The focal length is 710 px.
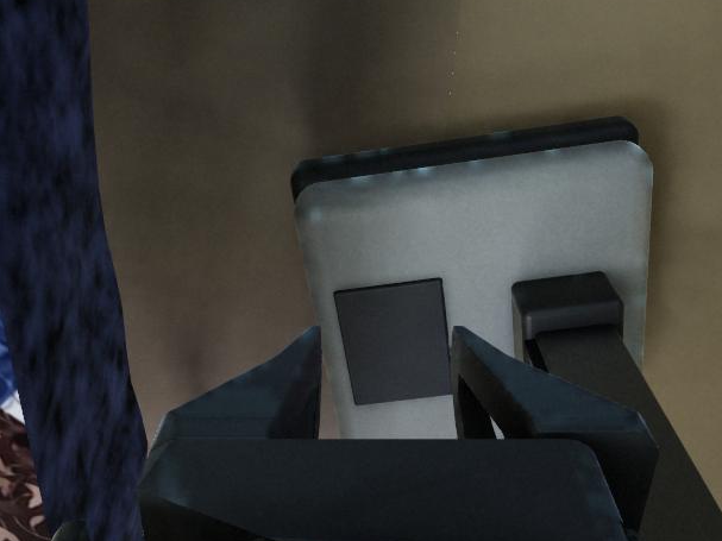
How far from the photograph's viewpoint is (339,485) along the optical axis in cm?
10.5

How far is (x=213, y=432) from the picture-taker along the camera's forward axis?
11.2 centimetres

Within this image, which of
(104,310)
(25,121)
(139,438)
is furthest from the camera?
(139,438)

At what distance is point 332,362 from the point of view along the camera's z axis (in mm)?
1035

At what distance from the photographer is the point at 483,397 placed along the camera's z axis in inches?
5.90

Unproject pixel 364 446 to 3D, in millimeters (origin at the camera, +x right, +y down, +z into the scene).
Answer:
(1, 27, 110)

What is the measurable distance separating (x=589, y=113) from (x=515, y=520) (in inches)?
40.95

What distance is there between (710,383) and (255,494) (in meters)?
1.370

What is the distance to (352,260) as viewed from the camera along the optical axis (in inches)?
37.22

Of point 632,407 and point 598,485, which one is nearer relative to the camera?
point 598,485

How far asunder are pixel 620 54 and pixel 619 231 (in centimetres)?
27.3

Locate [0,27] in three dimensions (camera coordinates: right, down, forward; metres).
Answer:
(-0.155, -0.105, 0.305)

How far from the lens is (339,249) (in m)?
0.937

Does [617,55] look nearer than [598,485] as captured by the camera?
No

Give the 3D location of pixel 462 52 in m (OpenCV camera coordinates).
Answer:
(0.144, -0.310, 1.008)

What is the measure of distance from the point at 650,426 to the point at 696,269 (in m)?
0.546

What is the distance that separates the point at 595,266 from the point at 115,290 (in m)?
0.670

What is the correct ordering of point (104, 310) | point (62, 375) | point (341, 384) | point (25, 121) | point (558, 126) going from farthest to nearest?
point (341, 384) > point (558, 126) > point (104, 310) > point (62, 375) > point (25, 121)

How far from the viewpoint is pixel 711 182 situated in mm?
1105

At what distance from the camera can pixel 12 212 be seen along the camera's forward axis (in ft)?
1.060

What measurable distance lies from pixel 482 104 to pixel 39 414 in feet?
2.711

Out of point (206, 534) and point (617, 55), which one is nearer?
point (206, 534)

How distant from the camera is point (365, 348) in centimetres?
100.6
